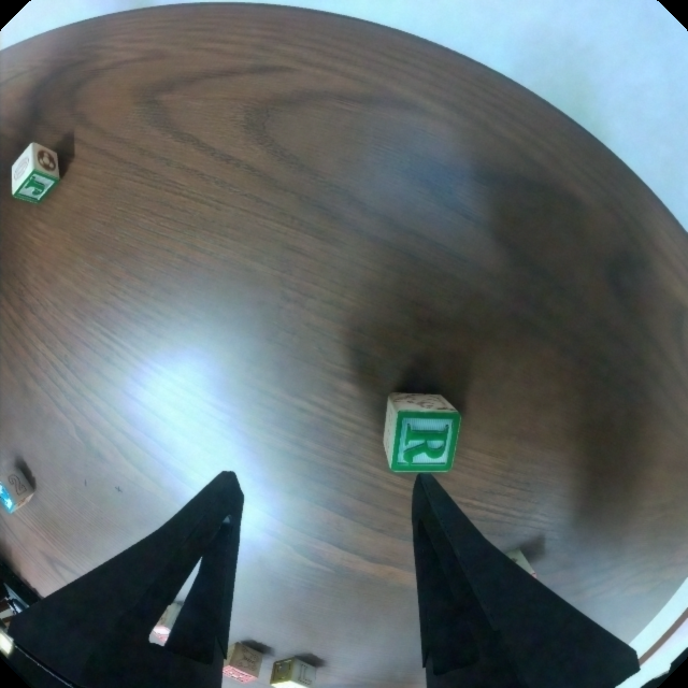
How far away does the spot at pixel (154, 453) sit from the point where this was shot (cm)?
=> roughly 16.9 centimeters
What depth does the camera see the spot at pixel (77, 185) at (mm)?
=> roughly 150 millimeters
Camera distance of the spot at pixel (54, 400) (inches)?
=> roughly 6.6 inches
